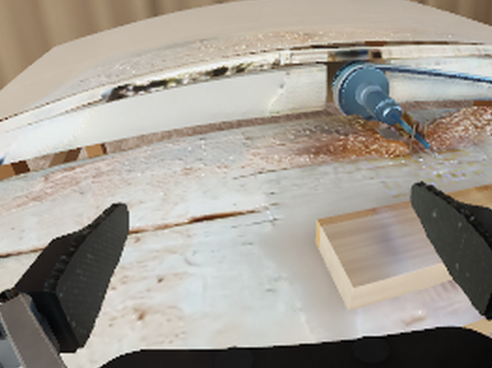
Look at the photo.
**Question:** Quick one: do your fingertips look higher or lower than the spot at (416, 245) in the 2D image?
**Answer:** higher

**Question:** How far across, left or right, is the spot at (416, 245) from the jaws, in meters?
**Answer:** 0.133 to the right

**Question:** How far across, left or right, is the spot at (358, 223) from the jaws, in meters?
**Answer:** 0.090 to the right

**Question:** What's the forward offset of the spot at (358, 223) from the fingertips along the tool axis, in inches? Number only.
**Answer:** 5.5

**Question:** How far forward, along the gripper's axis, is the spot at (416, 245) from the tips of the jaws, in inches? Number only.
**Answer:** 4.2

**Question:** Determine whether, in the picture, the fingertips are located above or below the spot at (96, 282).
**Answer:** above

